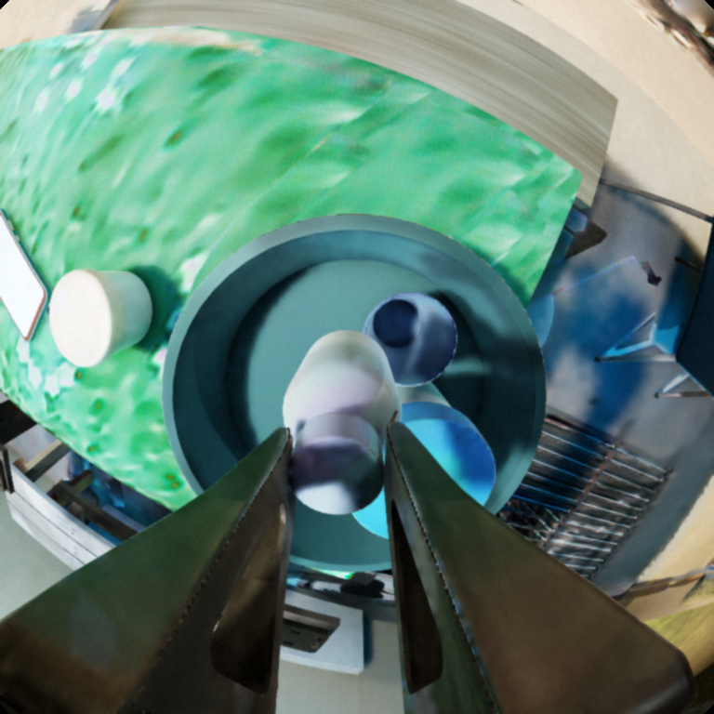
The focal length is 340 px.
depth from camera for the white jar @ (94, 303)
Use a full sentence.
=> The white jar @ (94, 303) is at a depth of 19.3 cm.
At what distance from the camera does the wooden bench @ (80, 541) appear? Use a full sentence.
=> From the look of it, the wooden bench @ (80, 541) is 60.2 cm from the camera.
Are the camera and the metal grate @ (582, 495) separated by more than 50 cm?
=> yes
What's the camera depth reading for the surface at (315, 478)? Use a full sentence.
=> The surface at (315, 478) lies at roughly 6.9 cm from the camera.
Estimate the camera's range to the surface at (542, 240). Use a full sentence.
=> From where the picture was taken, the surface at (542, 240) is about 24.8 cm away.
